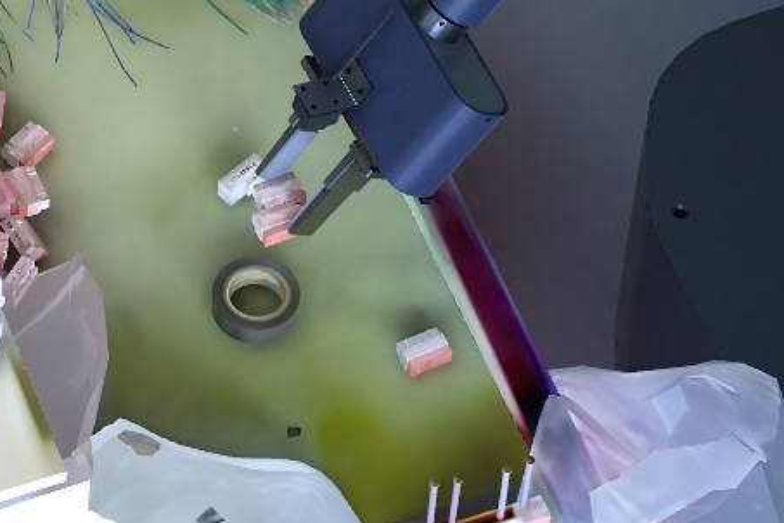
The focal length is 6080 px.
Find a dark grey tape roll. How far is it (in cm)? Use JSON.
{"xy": [276, 326], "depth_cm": 402.0}
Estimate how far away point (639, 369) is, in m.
4.67
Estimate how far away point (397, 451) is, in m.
3.98
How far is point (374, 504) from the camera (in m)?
3.96
